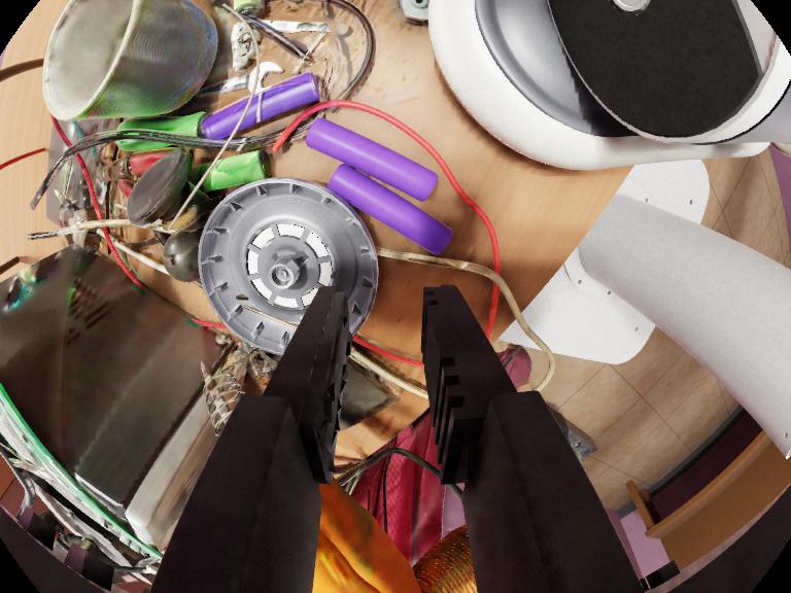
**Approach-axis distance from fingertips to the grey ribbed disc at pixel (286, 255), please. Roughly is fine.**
0.10 meters

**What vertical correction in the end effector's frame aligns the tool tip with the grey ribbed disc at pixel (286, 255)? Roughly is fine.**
0.02 meters down

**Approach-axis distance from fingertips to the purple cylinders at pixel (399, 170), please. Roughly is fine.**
0.09 meters

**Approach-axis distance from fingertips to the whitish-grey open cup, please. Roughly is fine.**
0.07 meters

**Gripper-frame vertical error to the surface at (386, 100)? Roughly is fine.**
0.06 meters up

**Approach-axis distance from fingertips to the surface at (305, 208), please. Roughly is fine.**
0.10 meters

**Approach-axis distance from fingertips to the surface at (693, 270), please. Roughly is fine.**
0.17 meters

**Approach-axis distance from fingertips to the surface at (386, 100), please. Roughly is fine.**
0.11 meters

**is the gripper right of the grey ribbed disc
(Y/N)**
Y

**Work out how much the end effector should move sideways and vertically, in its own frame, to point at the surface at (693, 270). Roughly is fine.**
0.36 meters right, 0.05 meters down

